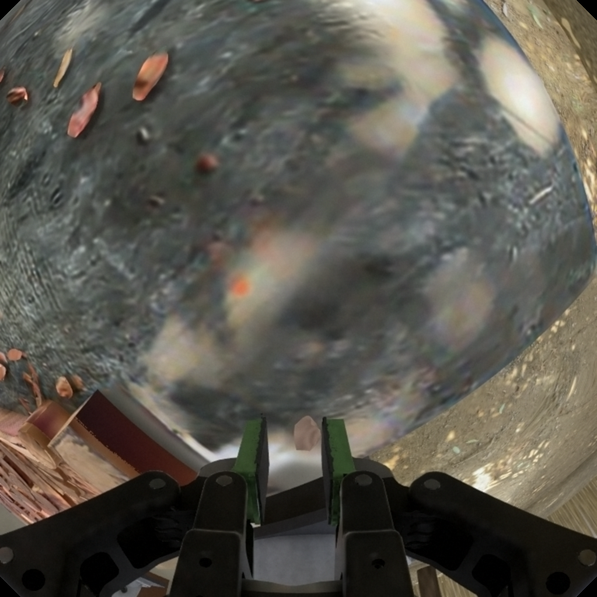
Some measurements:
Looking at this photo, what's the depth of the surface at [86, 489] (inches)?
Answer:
5.5 in
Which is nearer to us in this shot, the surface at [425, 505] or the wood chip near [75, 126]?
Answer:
The surface at [425, 505]
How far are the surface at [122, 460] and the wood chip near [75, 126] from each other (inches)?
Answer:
6.9 in
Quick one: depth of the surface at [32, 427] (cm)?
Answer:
11.4 cm
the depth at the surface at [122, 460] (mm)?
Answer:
120 mm
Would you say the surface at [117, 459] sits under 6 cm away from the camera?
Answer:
No
